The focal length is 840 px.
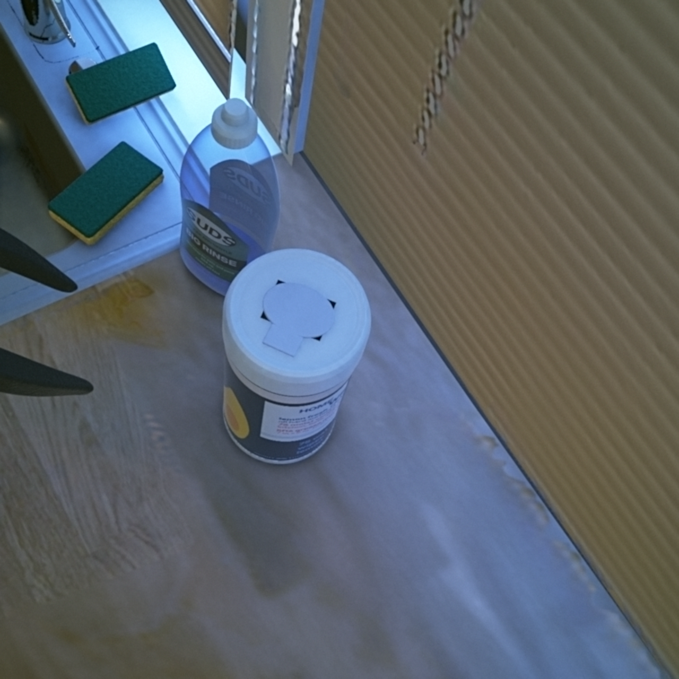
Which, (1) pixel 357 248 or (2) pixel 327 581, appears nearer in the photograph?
(2) pixel 327 581

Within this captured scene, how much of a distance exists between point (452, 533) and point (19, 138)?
2.451ft

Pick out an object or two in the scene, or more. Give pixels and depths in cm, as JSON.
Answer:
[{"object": "faucet handle", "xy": [51, 20], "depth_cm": 89.8}]

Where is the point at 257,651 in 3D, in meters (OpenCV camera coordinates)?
(-0.067, 0.254, 0.688)

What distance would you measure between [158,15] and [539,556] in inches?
27.98

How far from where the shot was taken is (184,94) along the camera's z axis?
91.5 cm

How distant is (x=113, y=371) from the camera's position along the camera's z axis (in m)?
0.775

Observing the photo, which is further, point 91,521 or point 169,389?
point 169,389

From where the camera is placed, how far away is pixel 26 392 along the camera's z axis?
507mm

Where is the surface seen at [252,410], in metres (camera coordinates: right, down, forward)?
(-0.068, 0.055, 0.656)

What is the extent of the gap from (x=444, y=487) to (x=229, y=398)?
22.0 cm

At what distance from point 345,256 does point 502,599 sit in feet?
1.185

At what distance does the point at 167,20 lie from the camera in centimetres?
95.7

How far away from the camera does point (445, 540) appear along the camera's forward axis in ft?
2.452

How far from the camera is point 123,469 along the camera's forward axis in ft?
2.418

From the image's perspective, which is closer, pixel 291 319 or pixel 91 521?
pixel 291 319

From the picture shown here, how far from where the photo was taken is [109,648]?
675mm

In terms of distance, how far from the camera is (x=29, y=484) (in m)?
0.721
